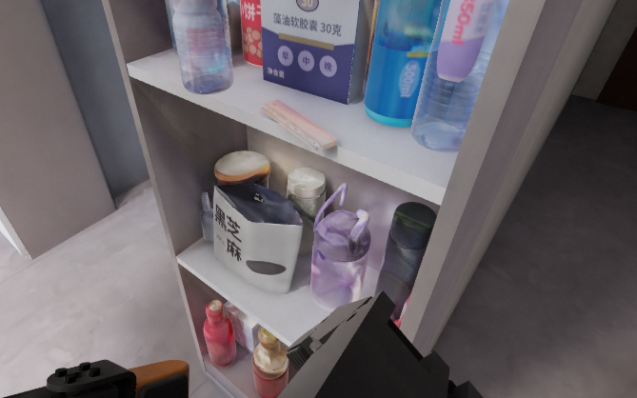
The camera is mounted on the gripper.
**Which is the more faraway one, the white snack bag @ (241, 229) or pixel (38, 327)?**
pixel (38, 327)

**At what distance from the camera does the purple bottle @ (342, 255) appear, in centimeters?**
57.4 centimeters

**Where along the depth axis is pixel (58, 234), counting from the camera, in centimeters?**
133.2 centimeters

**Quick check: how far is the purple bottle @ (342, 255) from the white snack bag @ (241, 229), in centimeters?**
17.3 centimeters

**If you stretched a string from pixel (160, 375) straight to pixel (14, 61), how long would it be, in centimeters?**
127.1 centimeters

**I want to know how far pixel (14, 61) is from the camera. I need it in centimeters.**
100.2 centimeters

